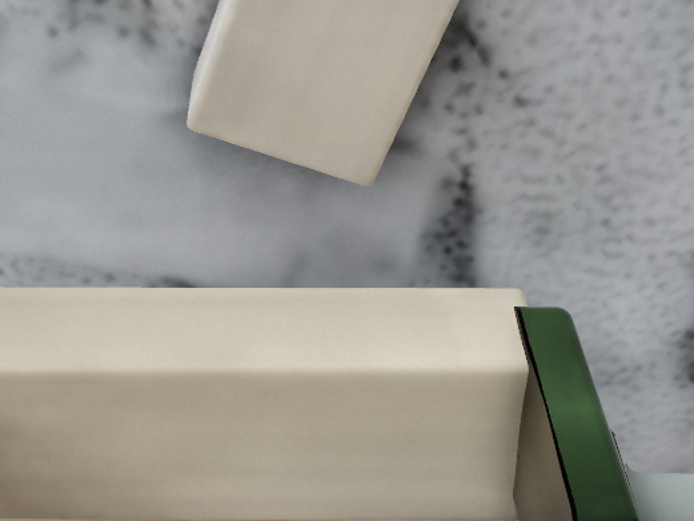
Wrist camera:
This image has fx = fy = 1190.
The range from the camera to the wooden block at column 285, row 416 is 0.136m.
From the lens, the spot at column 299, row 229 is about 0.172m away.
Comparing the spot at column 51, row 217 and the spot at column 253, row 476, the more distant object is the spot at column 51, row 217.
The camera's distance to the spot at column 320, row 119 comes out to 0.145m.
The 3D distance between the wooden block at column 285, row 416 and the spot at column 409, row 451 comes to 0.015m.
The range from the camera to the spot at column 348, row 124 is 0.145m.
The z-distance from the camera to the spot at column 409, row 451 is 0.140m.
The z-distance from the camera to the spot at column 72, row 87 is 0.158m.
